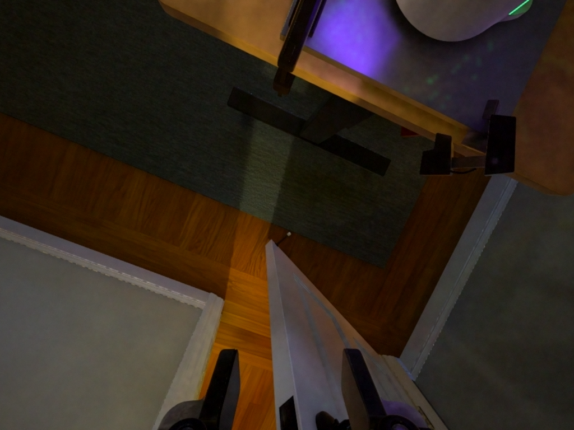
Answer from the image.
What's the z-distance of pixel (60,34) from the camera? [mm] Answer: 1025
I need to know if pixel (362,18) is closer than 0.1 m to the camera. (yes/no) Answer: no
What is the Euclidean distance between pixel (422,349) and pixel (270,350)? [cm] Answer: 68.4
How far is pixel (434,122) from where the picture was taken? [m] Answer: 0.351
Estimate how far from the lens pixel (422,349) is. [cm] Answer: 123.4
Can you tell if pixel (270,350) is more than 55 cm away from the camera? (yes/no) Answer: yes
